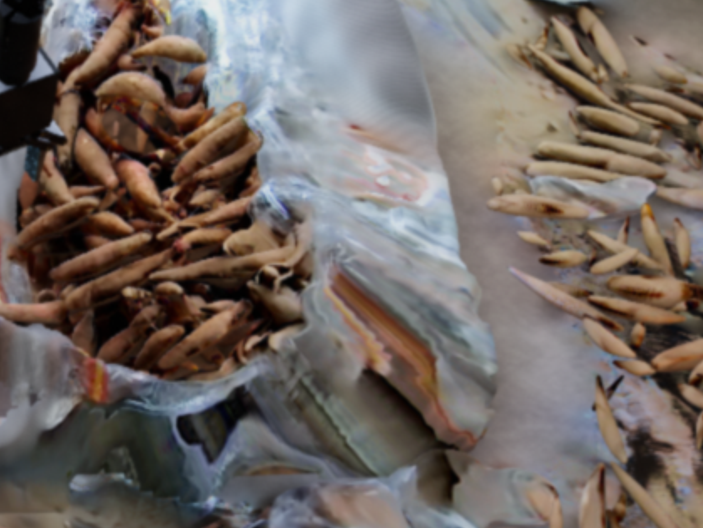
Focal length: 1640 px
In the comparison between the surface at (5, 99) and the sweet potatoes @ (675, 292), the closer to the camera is the surface at (5, 99).
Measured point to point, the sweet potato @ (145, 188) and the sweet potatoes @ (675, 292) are 0.75 m apart.
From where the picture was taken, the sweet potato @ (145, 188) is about 1.91 m away.
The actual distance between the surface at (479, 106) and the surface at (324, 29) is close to 0.37 m.
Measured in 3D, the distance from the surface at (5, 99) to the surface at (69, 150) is 0.25 m.
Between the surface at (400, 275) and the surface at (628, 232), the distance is 0.47 m.
